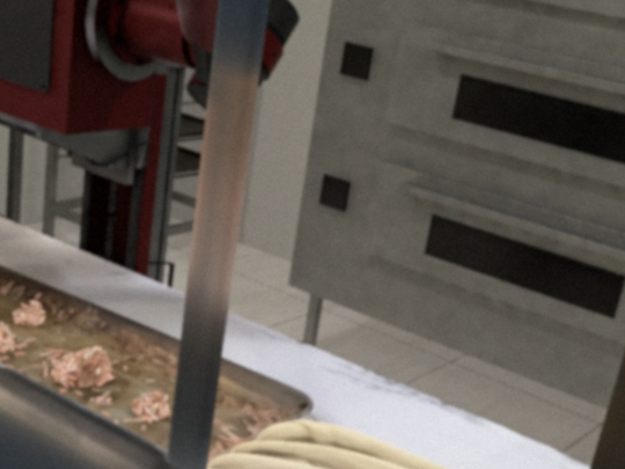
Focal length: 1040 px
### the depth at the surface at x=30, y=122 (feet)? Format: JSON
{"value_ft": 5.2}

### How much distance lies between the surface at x=6, y=41 and the surface at x=140, y=166, point to point (feet)? Format: JSON
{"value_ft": 1.1}

### In this picture, how far from the camera is the surface at x=140, y=166 (feet)? Format: JSON
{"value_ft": 5.9}

